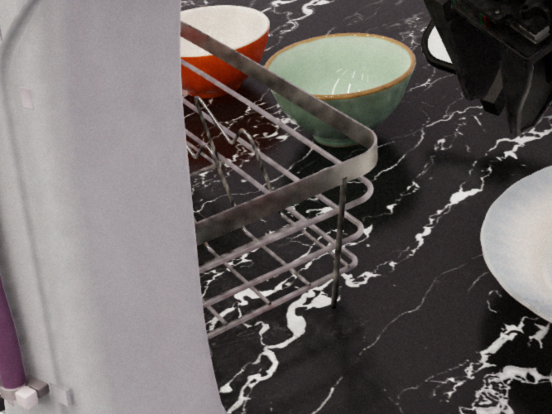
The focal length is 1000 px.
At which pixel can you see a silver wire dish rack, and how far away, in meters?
[343, 171], 0.571 meters

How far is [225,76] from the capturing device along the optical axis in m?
0.892

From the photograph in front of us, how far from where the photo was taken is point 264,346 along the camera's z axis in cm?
61.6

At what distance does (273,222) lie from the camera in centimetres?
73.5

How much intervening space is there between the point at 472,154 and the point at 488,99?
0.143 feet

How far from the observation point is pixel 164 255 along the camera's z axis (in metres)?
0.274

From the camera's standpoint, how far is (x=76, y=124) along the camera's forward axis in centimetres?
23.5

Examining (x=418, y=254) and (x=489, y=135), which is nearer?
(x=418, y=254)

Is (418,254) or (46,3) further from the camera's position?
(418,254)

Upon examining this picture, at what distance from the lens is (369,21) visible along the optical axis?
3.420 ft

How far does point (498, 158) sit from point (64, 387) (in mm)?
568

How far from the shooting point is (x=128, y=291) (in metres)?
0.265

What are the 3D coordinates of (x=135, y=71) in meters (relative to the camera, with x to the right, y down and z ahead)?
(-0.035, -0.033, 0.245)

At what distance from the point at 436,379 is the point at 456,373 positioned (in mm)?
12

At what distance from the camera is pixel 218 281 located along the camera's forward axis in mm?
679

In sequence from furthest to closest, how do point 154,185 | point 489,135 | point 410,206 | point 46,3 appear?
point 489,135 → point 410,206 → point 154,185 → point 46,3

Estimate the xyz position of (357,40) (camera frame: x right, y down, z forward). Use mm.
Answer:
(69, -140, 855)

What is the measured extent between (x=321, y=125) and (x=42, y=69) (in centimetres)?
57.0
